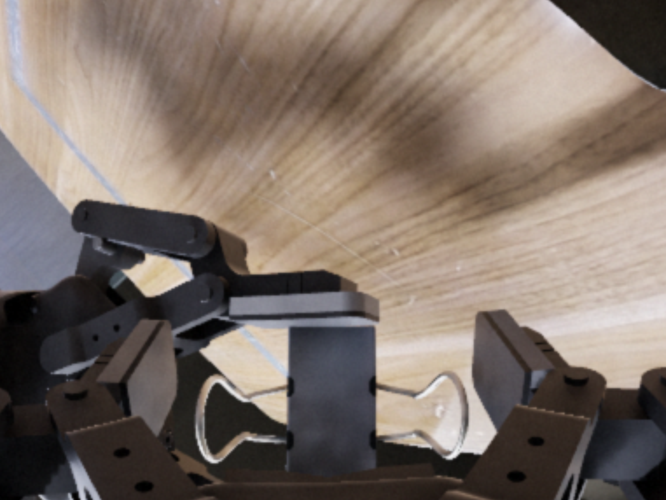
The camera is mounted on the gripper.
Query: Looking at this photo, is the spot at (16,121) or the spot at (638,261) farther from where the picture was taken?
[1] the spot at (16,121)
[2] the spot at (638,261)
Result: 1
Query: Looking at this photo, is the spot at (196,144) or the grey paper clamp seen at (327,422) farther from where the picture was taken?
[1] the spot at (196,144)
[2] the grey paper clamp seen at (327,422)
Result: 1
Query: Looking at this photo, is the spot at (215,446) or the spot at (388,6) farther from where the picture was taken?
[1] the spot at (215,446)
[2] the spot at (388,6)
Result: 1
